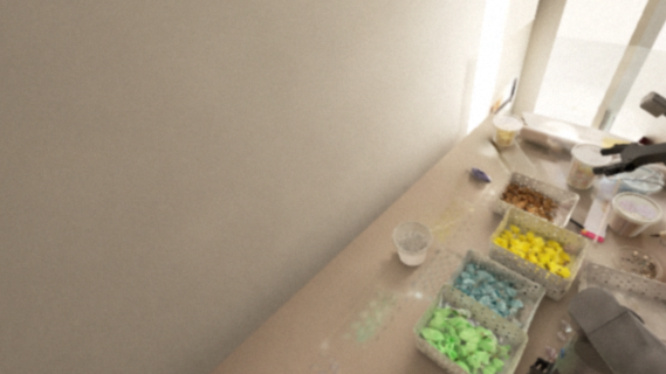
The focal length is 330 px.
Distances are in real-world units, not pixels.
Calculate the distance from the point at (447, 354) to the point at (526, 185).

Close to 557 mm.

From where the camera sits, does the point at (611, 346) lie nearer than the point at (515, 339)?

Yes

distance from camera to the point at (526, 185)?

923 mm.

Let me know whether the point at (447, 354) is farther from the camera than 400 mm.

Yes

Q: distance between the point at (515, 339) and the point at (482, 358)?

roughly 78 mm

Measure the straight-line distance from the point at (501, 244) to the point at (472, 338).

About 254 mm apart.

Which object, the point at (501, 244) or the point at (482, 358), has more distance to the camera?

The point at (501, 244) sits farther back.

